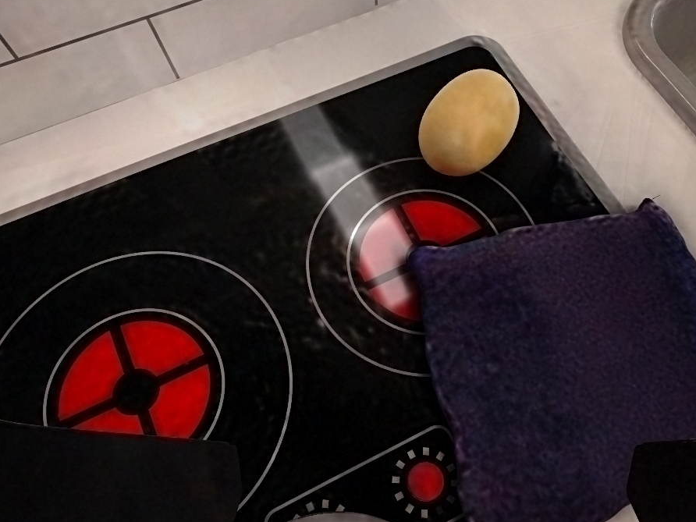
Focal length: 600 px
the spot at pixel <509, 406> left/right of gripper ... right
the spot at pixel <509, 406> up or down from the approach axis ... down
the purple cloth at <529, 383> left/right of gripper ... right
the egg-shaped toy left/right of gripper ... right
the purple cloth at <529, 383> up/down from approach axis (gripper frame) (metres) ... down by 0.04
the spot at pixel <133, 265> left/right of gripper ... left
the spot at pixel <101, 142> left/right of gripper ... left
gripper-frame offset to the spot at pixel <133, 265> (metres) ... left by 0.10, down by 0.01, forward by 0.11
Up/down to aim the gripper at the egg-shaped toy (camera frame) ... up
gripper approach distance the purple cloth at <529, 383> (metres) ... 0.08
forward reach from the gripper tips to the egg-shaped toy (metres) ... 0.13
